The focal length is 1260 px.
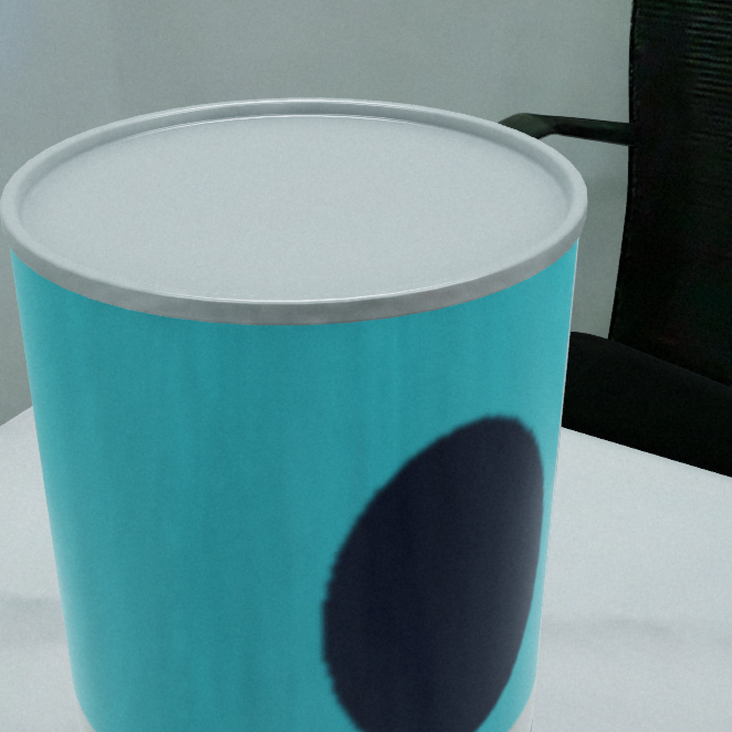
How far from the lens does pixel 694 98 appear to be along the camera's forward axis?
988mm

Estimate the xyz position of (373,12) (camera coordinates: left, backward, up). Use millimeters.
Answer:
(-7, -1252, 349)

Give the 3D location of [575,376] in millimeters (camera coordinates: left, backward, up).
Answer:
(-172, -1036, -9)

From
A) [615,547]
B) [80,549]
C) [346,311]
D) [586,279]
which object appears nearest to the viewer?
[346,311]

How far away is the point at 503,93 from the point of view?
1.21 metres

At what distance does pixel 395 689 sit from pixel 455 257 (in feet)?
0.15

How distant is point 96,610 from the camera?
0.454 ft

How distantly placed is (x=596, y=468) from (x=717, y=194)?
0.67m

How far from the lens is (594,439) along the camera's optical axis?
404mm

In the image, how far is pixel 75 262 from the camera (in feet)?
0.40

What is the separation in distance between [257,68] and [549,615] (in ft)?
3.65

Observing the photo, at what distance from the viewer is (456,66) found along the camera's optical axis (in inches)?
48.26

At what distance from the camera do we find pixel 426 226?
131mm

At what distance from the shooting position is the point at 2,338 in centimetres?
141.1

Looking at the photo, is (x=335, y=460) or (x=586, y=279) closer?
(x=335, y=460)

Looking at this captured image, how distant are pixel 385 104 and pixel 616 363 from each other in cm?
91.9

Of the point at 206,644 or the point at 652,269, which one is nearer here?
the point at 206,644
